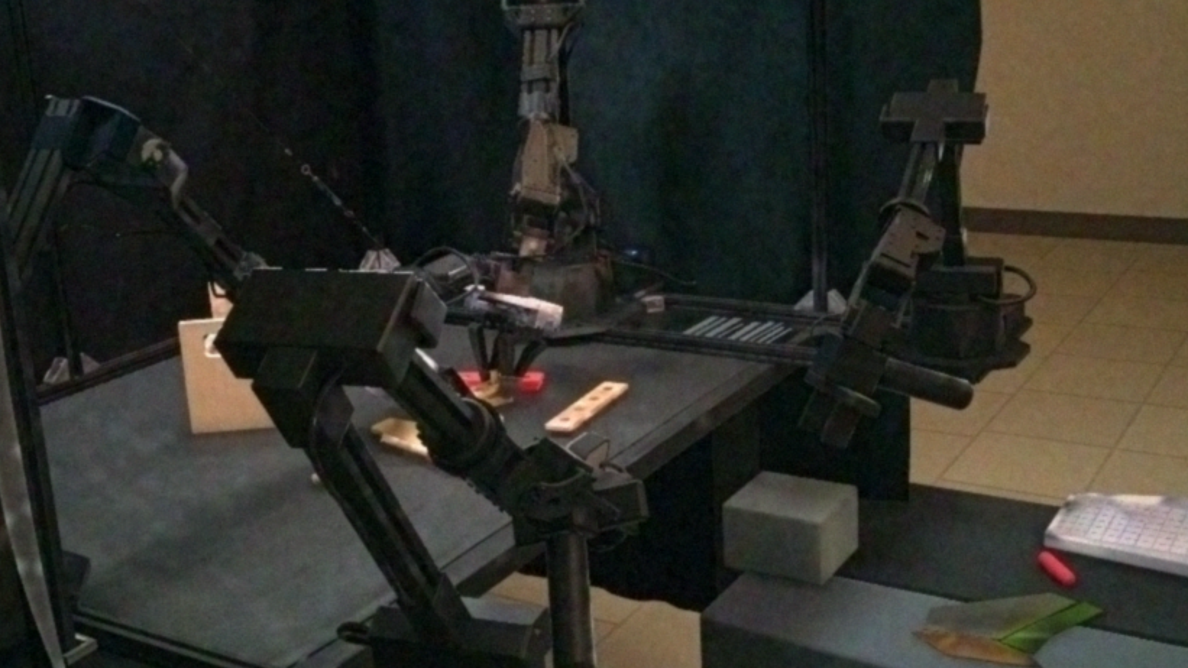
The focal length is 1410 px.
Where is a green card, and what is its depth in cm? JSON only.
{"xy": [1042, 629], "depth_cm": 153.6}
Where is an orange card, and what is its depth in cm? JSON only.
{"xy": [977, 651], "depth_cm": 150.1}
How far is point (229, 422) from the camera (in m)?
1.571
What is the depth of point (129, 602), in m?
1.176
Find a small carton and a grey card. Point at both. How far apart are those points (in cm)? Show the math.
Small carton: at (818, 521), depth ≈ 165.2 cm
Grey card: at (1026, 607), depth ≈ 158.6 cm
Difference across the image ≈ 23.9 cm
Depth difference = 165.2 - 158.6 = 6.6 cm
Straight-line distance = √(difference across the image² + depth difference²) = √(23.9² + 6.6²) = 24.8 cm
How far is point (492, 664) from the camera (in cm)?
81.1
